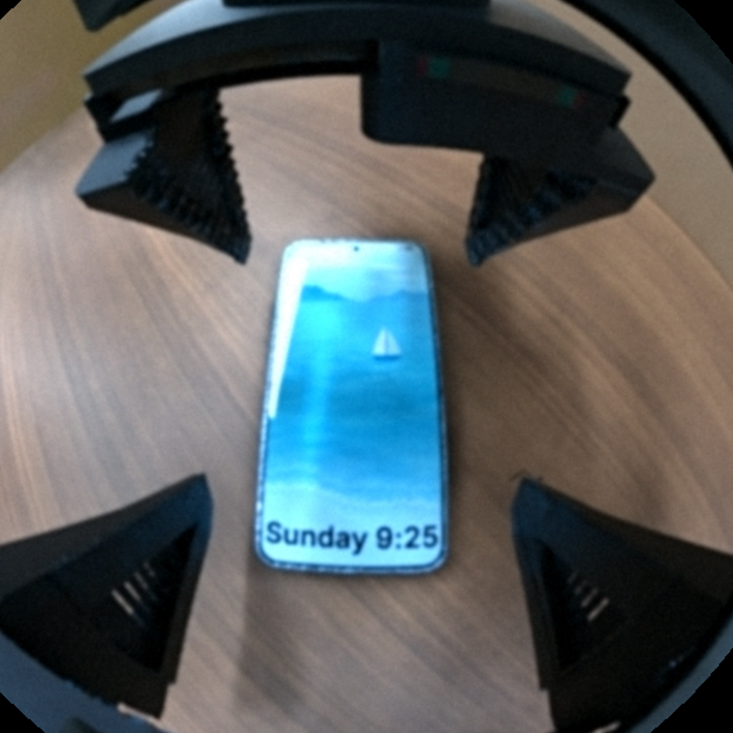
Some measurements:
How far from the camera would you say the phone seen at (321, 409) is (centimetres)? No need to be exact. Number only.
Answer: 13
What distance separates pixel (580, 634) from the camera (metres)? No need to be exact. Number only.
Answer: 0.05
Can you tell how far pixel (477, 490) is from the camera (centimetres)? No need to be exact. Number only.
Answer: 12
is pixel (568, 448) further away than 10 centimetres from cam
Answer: Yes.
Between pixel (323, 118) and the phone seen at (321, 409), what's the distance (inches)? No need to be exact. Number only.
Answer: 9
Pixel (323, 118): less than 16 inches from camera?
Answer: Yes.
